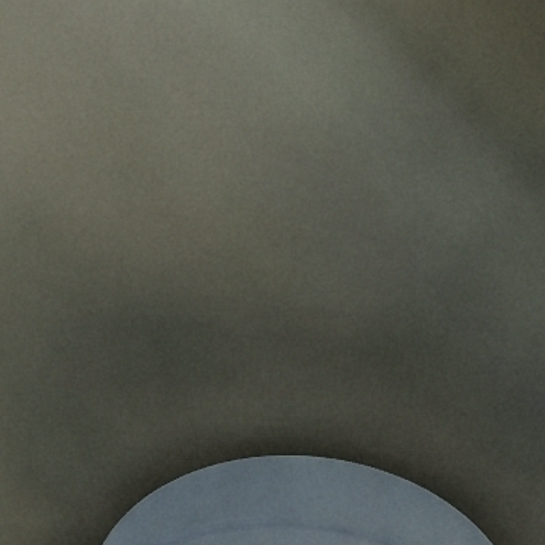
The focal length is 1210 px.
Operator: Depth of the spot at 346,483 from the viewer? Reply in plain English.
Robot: The depth is 10 centimeters.
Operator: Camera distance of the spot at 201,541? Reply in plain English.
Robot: It's 10 centimeters away.
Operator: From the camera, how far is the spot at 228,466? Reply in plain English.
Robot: The spot at 228,466 sits about 10 centimeters away.
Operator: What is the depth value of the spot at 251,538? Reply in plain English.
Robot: 9 centimeters, roughly.
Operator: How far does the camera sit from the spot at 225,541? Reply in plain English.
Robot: That's 9 centimeters.
